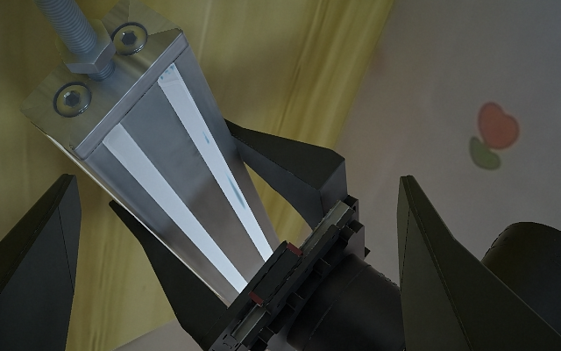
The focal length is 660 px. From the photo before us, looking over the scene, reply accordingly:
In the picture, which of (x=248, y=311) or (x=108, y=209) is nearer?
(x=248, y=311)

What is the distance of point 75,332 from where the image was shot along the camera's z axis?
1.798 ft

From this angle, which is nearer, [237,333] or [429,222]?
[429,222]

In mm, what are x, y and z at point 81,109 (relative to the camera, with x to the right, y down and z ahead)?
(-70, -23, 232)

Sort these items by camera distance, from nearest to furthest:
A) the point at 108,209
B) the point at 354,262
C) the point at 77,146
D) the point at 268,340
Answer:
the point at 77,146 → the point at 268,340 → the point at 354,262 → the point at 108,209

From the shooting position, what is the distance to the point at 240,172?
1.175 ft

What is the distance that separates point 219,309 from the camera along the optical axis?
0.968 feet

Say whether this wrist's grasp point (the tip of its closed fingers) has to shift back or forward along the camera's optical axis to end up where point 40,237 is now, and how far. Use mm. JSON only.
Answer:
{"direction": "back", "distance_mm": 28}

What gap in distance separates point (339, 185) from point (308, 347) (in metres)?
0.080

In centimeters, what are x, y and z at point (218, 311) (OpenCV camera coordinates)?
(-2.8, 6.0, 29.5)

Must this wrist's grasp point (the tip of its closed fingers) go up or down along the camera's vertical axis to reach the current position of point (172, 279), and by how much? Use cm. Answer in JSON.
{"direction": "down", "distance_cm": 3.6}

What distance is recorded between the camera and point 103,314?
558 mm

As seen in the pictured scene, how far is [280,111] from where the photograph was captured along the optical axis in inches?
20.20

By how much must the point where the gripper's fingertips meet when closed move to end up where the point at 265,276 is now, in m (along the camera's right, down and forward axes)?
(0.003, 0.034, 0.136)

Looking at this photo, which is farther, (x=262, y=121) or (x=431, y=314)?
(x=262, y=121)

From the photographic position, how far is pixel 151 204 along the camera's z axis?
0.966 ft

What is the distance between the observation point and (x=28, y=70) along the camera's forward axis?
335 mm

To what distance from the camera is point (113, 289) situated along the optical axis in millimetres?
539

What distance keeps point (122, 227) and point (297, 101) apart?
165 mm

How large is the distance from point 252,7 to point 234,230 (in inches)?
5.43

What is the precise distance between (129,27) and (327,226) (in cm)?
12.9

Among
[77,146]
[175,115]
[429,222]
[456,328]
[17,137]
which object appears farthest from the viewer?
[17,137]

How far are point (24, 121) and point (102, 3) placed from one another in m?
0.078

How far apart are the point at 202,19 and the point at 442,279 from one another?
300 millimetres

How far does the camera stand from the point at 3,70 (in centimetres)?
32.5

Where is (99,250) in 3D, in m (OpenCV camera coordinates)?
(-0.133, 0.055, 0.487)

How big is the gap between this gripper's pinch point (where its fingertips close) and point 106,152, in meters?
0.098
